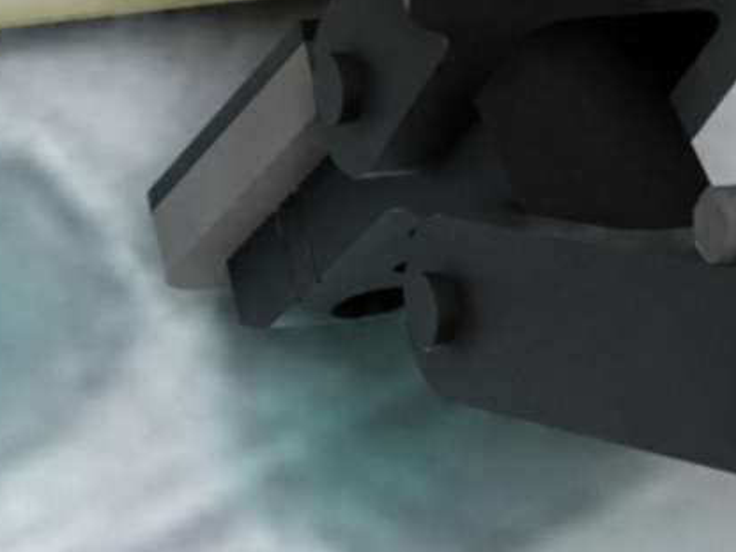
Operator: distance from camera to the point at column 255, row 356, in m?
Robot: Approximately 0.387 meters.
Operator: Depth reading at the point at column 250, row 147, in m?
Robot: Close to 0.358 meters.
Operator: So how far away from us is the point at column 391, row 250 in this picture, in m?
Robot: 0.357 meters, roughly.
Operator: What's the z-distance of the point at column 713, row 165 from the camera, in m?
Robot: About 0.396 meters.
